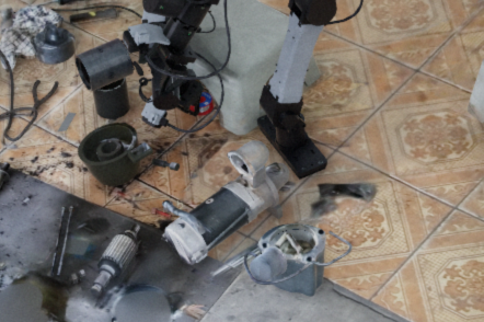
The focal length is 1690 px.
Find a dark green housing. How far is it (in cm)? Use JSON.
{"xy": [116, 146], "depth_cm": 357.5}
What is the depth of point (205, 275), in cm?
336.7
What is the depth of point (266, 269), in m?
3.22
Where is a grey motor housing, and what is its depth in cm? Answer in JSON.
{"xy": [100, 65], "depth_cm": 362.0}
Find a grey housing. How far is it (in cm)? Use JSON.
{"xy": [299, 245], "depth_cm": 326.8}
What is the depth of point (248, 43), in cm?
362.5
